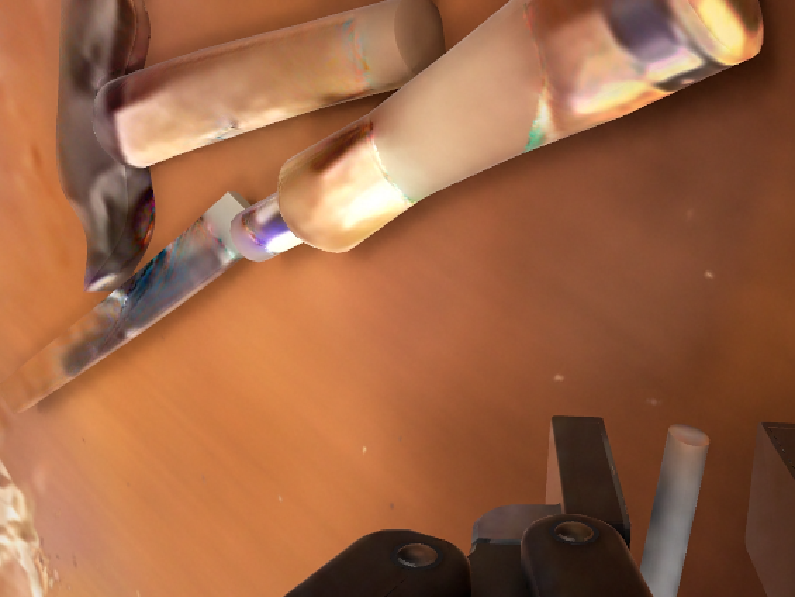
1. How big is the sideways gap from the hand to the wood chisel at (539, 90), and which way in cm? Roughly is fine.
Left: 2 cm
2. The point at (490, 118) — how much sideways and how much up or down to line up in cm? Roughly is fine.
Left: 3 cm, up: 5 cm
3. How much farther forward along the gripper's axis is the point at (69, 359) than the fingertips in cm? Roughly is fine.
20 cm
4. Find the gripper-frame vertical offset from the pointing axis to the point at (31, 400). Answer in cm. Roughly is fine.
Down: 7 cm
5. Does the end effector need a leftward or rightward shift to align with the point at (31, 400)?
Left
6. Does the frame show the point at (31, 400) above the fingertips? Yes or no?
Yes
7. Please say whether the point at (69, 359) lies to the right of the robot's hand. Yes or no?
No
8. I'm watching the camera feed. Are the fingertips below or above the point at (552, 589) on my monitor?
Above
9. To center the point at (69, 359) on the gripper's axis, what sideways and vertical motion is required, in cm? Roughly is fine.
Left: 18 cm, down: 5 cm
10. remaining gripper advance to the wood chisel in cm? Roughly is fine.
8 cm
